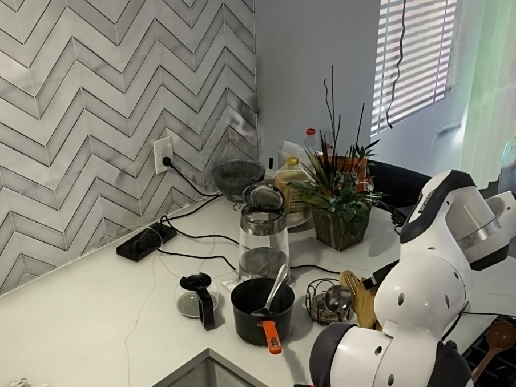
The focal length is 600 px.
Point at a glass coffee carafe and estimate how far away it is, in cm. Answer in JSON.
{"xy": [201, 304], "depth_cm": 164.0}
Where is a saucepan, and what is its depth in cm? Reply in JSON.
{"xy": [261, 328], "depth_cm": 153.9}
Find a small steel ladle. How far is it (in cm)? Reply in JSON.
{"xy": [332, 302], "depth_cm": 137.1}
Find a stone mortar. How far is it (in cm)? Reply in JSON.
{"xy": [231, 172], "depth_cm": 233.0}
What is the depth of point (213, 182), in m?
2.340
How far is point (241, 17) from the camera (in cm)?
215.8
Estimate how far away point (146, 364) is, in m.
1.544
